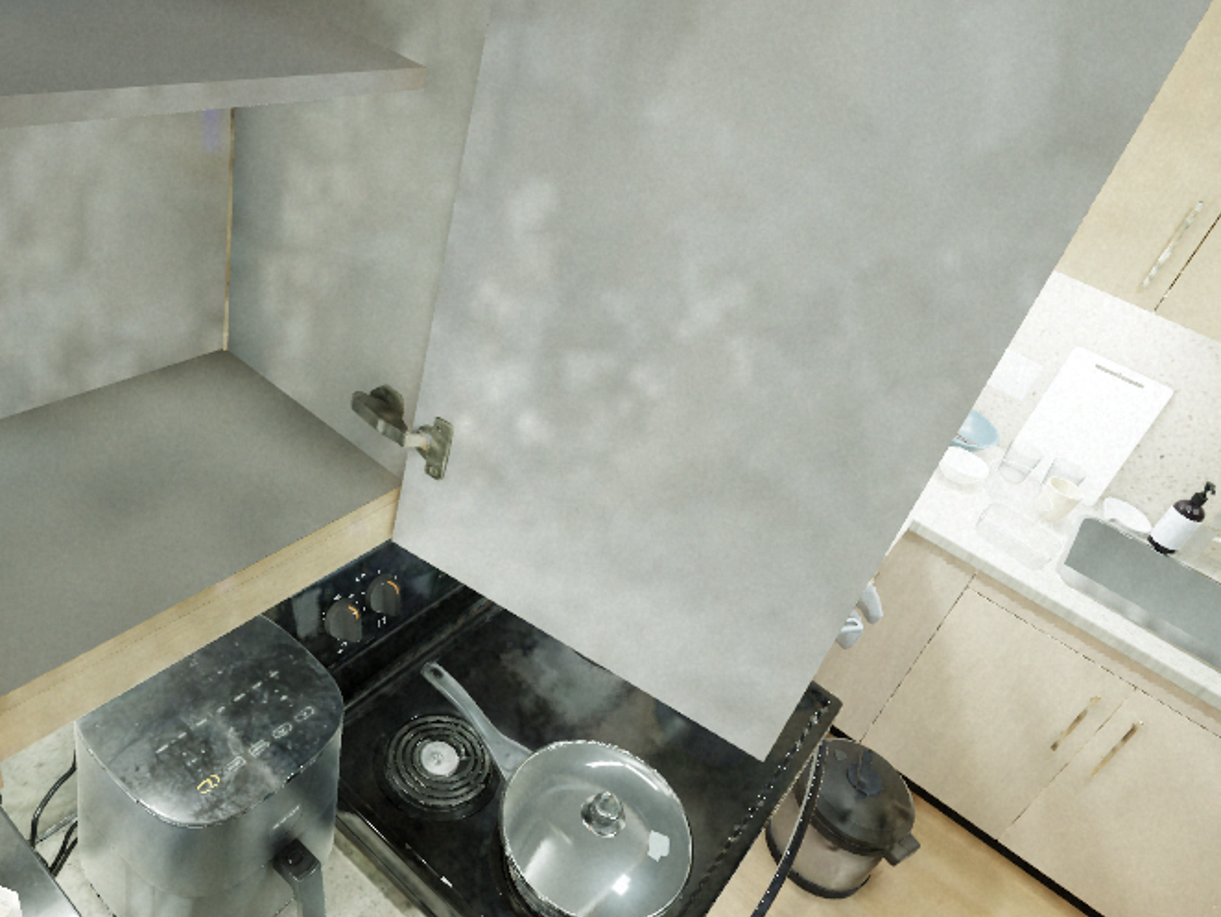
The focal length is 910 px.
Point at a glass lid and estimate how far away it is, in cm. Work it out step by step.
Location: (605, 799)
Edge pixels: (522, 761), (670, 909)
Size in pixels = sqrt((670 - 522)**2 + (909 - 761)**2) = 209 px
True size ~ 26.5 cm
Depth = focal length * true size / size in pixels = 910 * 26.5 / 209 = 115.4 cm
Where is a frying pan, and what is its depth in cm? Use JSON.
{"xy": [511, 753], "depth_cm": 127.5}
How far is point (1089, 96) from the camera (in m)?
0.488
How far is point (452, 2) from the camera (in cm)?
65.1
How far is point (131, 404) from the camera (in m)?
0.876
